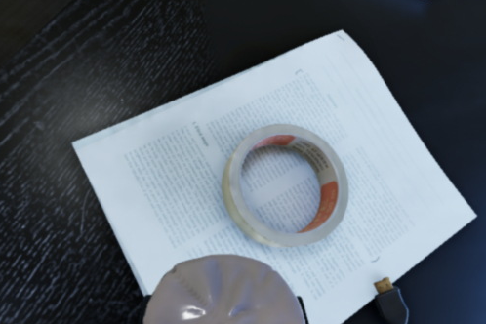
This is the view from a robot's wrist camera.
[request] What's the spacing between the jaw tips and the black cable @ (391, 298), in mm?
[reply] 196 millimeters
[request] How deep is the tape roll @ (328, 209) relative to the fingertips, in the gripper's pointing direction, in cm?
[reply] 12.3 centimeters
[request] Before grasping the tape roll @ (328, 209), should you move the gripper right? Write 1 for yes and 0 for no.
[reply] 1
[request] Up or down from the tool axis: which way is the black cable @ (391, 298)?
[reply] down
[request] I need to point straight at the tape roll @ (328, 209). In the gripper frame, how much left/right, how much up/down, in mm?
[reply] 86 millimeters to the right and 42 millimeters down
